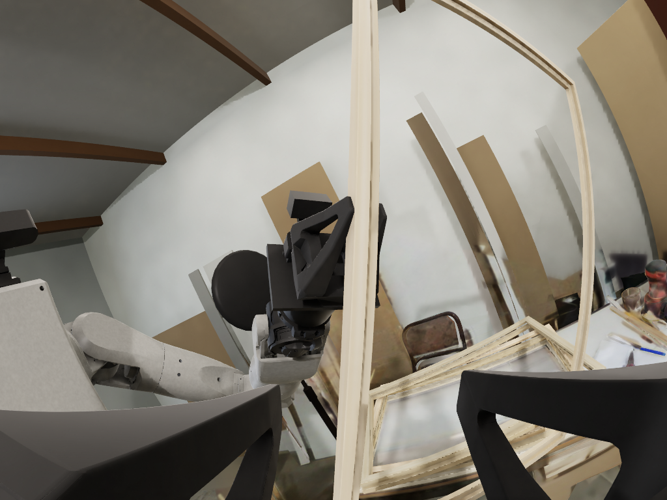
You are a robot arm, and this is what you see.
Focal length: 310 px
What's the distance from my viewpoint to the surface at [139, 370]? (in cm)
Roughly 49.2 cm
What's the distance from my viewpoint to the surface at [96, 55]? (in cm)
Roughly 112.9 cm
What's the distance from my viewpoint to the surface at [417, 345]? (in cm)
Roughly 187.4 cm
What's the distance from my viewpoint to the surface at [367, 274]? (in cm)
Roughly 22.0 cm
